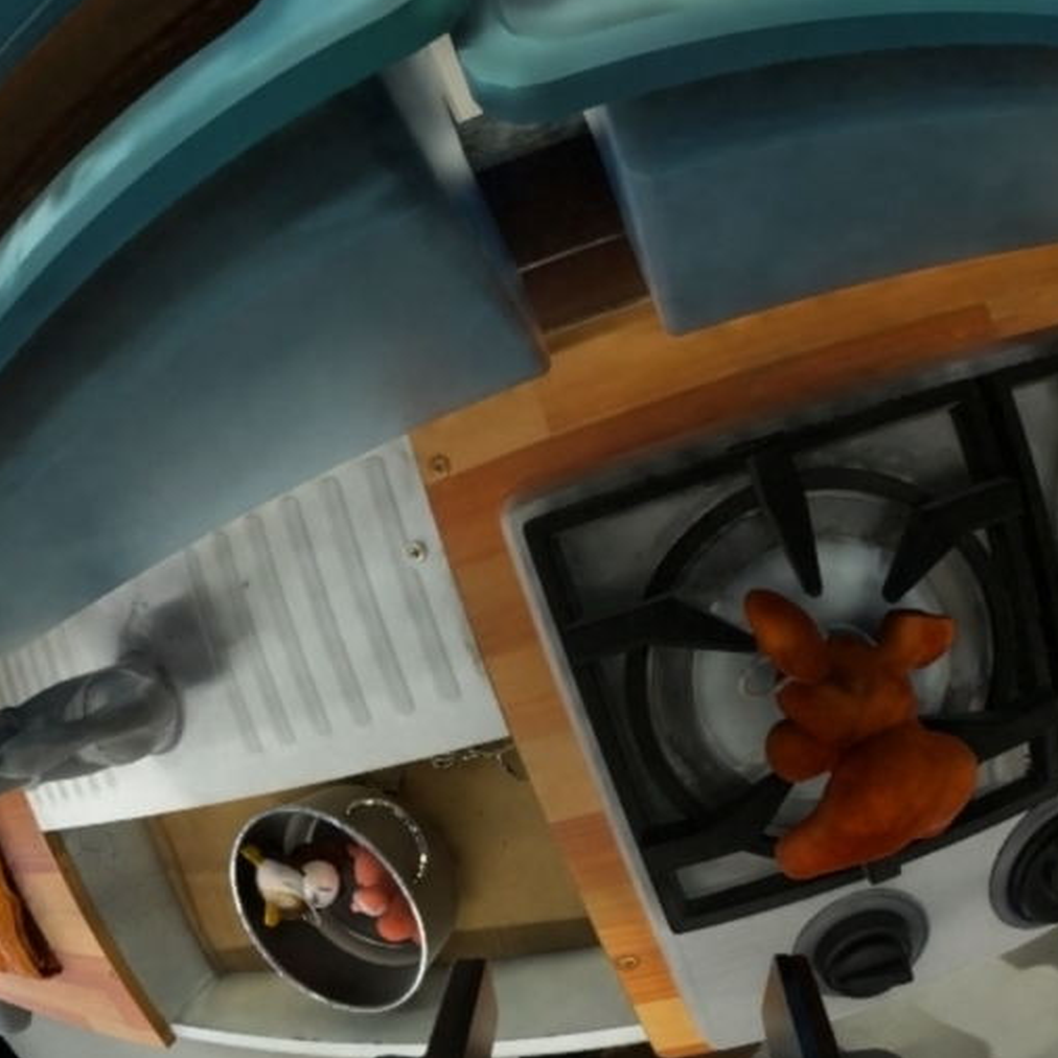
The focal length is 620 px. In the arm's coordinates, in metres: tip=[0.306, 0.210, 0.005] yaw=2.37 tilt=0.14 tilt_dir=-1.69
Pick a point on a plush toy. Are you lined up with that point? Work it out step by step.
Plush toy: pixel (323, 866)
Going straight down, the gripper lands at: (642, 856)
Offset right in the image ≈ -0.172 m
Offset up in the image ≈ -0.080 m
Image right, in the arm's axes = (cos(yaw), sin(yaw)) = (cos(2.37), sin(2.37)) = (-0.717, 0.697)
Image up, in the arm's axes = (-sin(yaw), cos(yaw)) = (-0.697, -0.717)
Move = offset right × image right + offset up × image up = -0.172 × (-0.717, 0.697) + (-0.080) × (-0.697, -0.717) = (0.179, -0.063) m
Goal = tip + move = (0.306, 0.210) + (0.179, -0.063) = (0.485, 0.147) m
Length of the move = √(0.179² + (-0.063)²) = 0.190 m
Lined up (within 0.02 m)? 0.190 ≥ 0.02, so no
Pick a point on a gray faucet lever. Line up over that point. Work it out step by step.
Gray faucet lever: pixel (118, 699)
Going straight down, the gripper lands at: (642, 856)
Offset right in the image ≈ -0.159 m
Offset up in the image ≈ 0.046 m
Image right, in the arm's axes = (cos(yaw), sin(yaw)) = (cos(2.37), sin(2.37)) = (-0.717, 0.697)
Image up, in the arm's axes = (-sin(yaw), cos(yaw)) = (-0.697, -0.717)
Move = offset right × image right + offset up × image up = -0.159 × (-0.717, 0.697) + 0.046 × (-0.697, -0.717) = (0.082, -0.144) m
Goal = tip + move = (0.306, 0.210) + (0.082, -0.144) = (0.388, 0.066) m
Length of the move = √(0.082² + (-0.144)²) = 0.166 m
Lined up to begin with (within 0.02 m)? 0.166 ≥ 0.02, so no
